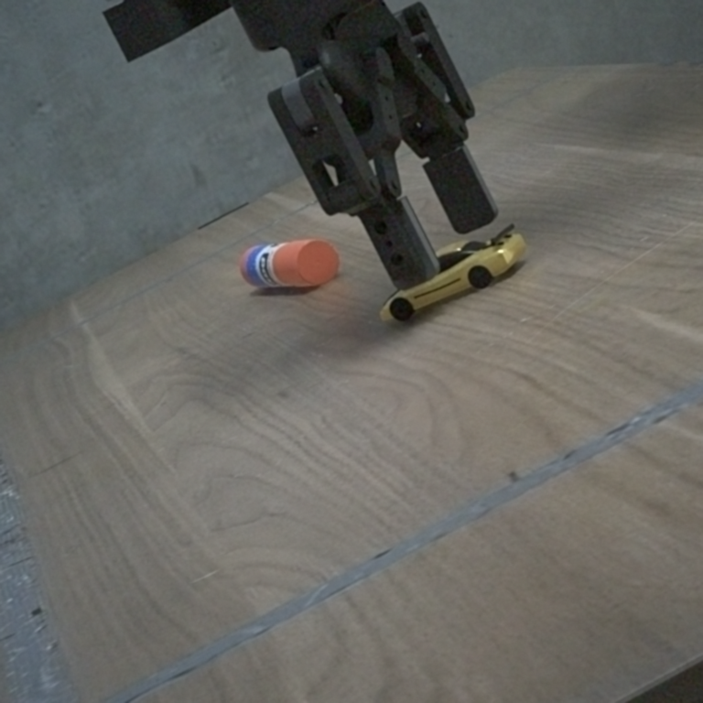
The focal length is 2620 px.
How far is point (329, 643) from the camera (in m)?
0.728
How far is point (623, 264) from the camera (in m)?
1.052
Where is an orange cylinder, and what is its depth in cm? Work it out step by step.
Location: (319, 258)
Edges: (306, 240), (309, 285)
Size in the image = sqrt((309 - 306)^2 + (285 - 240)^2) = 45 px
Real size: about 2.4 cm
Depth = focal length * real size / size in the image = 2620 * 2.4 / 45 = 139.7 cm
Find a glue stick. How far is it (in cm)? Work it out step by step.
Location: (264, 268)
Edges: (263, 245), (266, 287)
Size in the image = sqrt((266 - 263)^2 + (287 - 245)^2) = 42 px
Real size: about 2.4 cm
Depth = focal length * real size / size in the image = 2620 * 2.4 / 42 = 149.7 cm
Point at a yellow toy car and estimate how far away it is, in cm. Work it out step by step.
Location: (474, 273)
Edges: (388, 298), (524, 243)
Size in the image = sqrt((524 - 388)^2 + (298 - 243)^2) = 147 px
Real size: about 6.8 cm
Depth = focal length * real size / size in the image = 2620 * 6.8 / 147 = 121.2 cm
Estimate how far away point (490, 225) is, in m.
1.323
